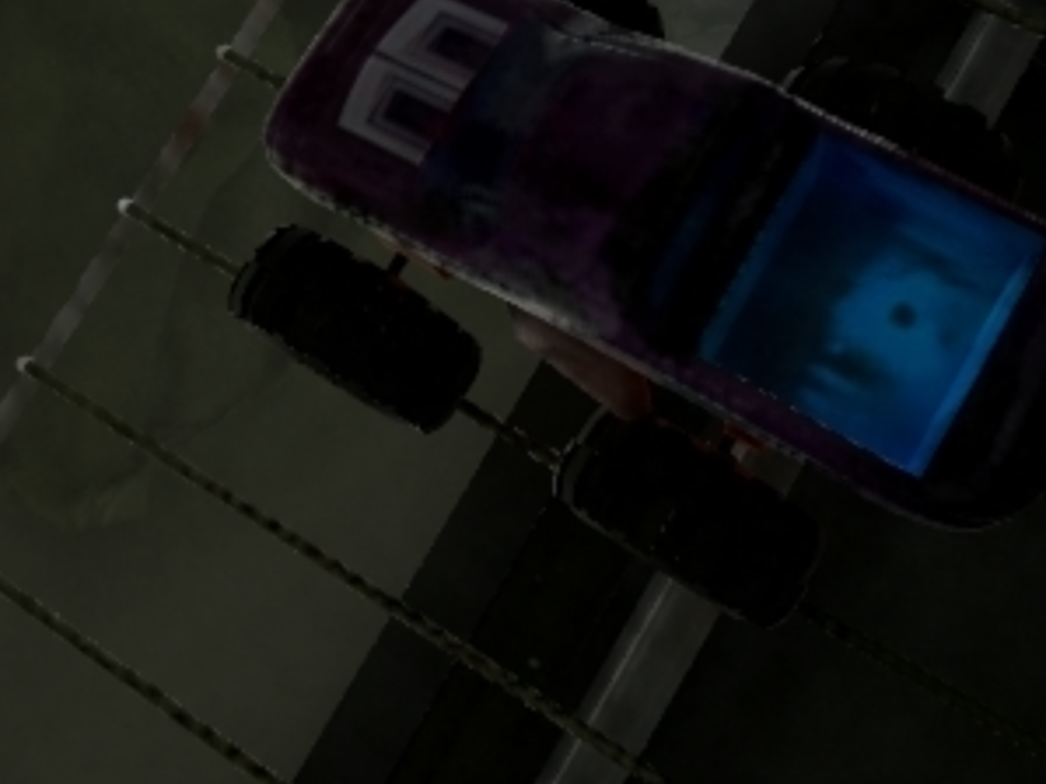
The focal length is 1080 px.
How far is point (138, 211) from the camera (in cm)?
13.8
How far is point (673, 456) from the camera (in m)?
0.10
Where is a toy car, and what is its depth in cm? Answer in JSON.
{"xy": [904, 323], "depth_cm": 8.3}
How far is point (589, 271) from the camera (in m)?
0.08
